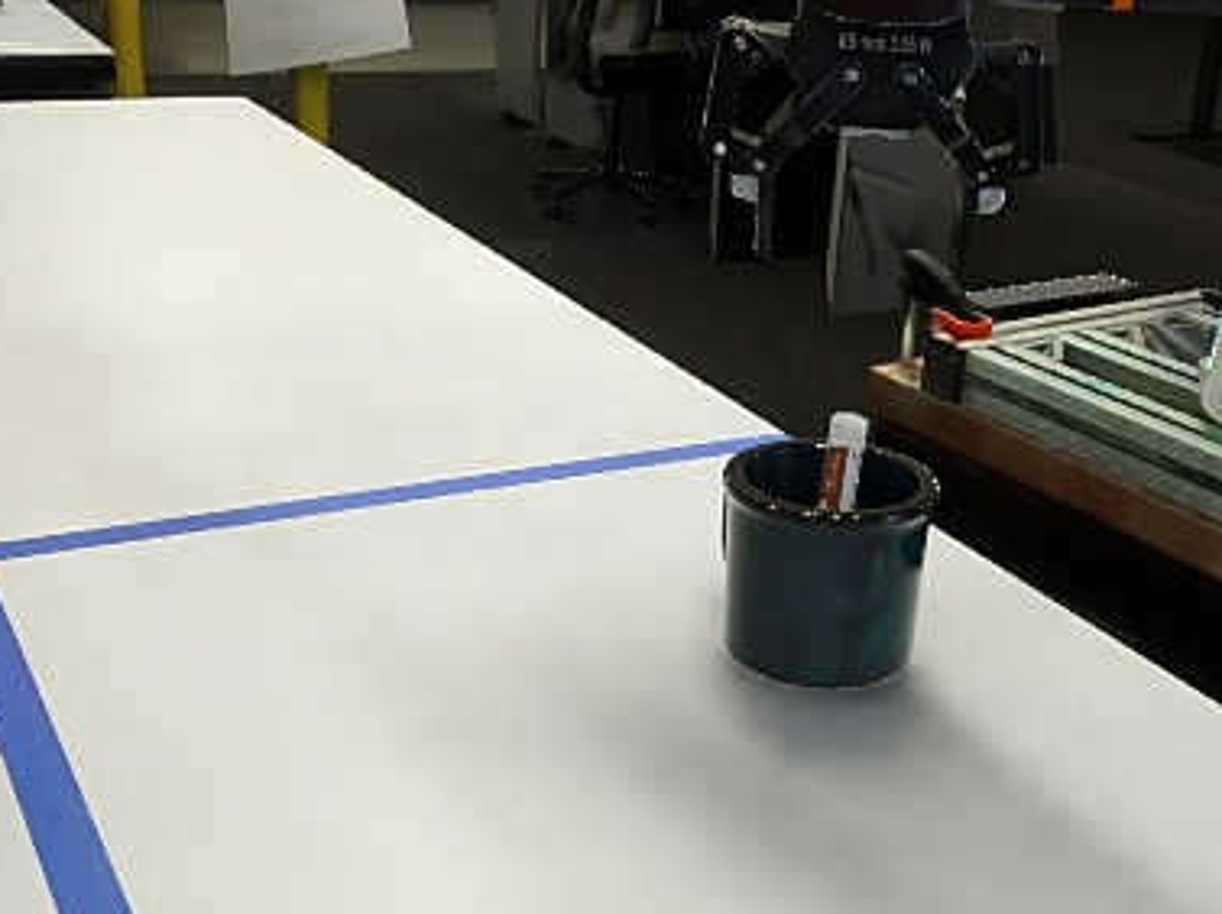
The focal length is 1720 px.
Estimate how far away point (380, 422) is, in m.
1.107
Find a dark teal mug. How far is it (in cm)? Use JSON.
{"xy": [808, 581], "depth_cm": 79.4}
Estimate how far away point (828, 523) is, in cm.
77.8
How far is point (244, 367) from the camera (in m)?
1.187
